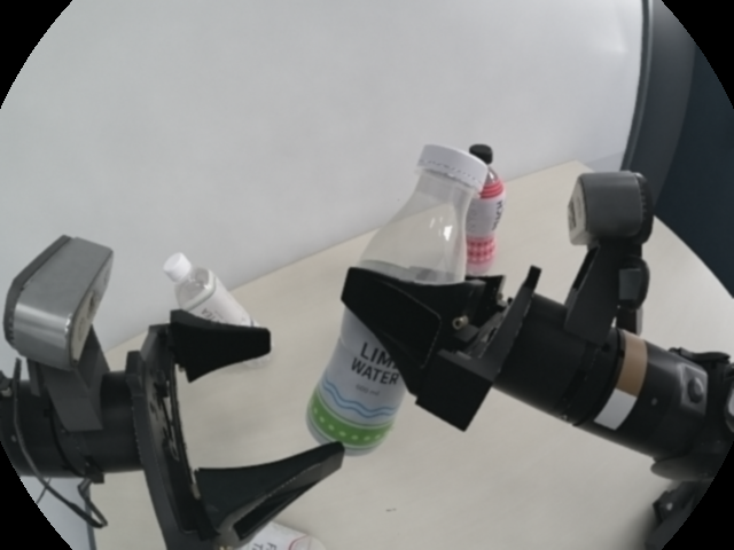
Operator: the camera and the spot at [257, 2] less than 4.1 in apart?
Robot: No
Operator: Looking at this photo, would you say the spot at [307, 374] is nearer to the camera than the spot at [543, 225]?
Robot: Yes
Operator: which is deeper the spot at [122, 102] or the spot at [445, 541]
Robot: spot at [122, 102]
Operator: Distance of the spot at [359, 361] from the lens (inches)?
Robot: 6.4
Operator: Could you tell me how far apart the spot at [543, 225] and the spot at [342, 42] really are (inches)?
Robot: 19.3
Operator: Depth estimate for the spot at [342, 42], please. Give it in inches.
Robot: 12.0
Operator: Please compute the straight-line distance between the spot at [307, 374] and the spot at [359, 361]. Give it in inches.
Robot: 10.0
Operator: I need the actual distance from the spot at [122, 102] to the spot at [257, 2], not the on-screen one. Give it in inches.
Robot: 9.3
